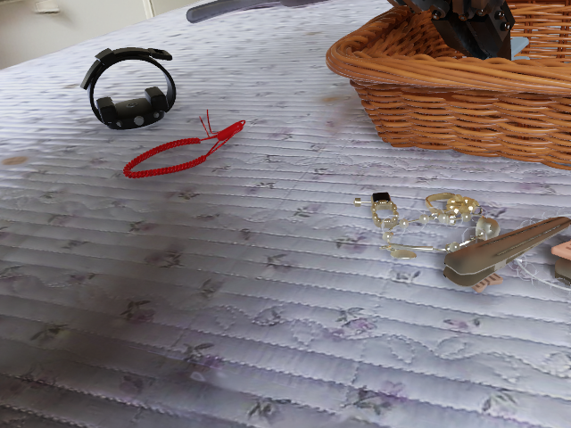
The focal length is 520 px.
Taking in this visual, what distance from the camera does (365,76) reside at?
27.7 centimetres

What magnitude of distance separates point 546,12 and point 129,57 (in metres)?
0.317

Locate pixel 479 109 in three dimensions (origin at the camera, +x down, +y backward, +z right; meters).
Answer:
(-0.056, -0.277, 0.104)

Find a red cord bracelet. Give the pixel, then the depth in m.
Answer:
(227, 133), 0.342 m

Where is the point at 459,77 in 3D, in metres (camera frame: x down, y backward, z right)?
(-0.067, -0.252, 0.085)

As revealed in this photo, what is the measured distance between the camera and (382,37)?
13.89 inches

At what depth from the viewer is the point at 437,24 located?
313 millimetres

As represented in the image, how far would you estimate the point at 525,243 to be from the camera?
203 mm

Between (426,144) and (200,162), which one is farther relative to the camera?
(200,162)

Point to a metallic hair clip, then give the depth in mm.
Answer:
(479, 263), 194 mm

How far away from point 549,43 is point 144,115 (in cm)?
31.2

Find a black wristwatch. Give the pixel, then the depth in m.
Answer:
(122,118), 0.406 m

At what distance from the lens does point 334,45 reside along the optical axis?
0.305m

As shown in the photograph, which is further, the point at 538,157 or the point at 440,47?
the point at 440,47

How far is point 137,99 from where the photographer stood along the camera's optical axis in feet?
1.445

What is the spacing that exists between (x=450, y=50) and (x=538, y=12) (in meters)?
0.068

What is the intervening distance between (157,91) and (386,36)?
0.618 ft

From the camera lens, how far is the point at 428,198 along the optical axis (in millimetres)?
260

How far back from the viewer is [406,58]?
0.271 meters

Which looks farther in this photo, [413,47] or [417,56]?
[413,47]
